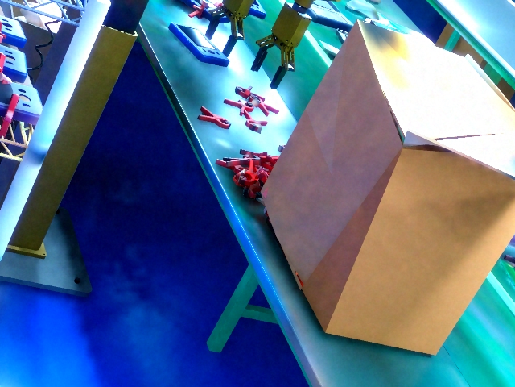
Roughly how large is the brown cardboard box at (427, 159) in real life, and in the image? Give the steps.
True size ≈ 58.2 cm
Opposite edges: (292, 273), (504, 96)
Size in the image = √((504 - 292)² + (273 - 96)²) = 276 px
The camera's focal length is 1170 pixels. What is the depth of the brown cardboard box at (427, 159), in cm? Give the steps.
Distance from the camera = focal length × true size / size in the image = 1170 × 58.2 / 276 = 246.7 cm
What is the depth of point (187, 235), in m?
3.917
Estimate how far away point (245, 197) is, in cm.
273.1
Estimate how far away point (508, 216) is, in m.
2.332
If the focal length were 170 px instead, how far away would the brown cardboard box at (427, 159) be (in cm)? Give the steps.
Distance from the camera = focal length × true size / size in the image = 170 × 58.2 / 276 = 35.8 cm
